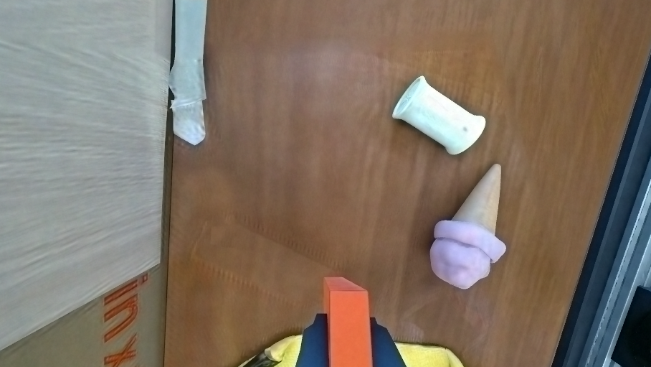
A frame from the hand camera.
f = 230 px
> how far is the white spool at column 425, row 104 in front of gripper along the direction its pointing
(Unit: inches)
3.5
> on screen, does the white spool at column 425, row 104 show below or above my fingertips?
above
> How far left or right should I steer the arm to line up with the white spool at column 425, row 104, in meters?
0.055 to the right
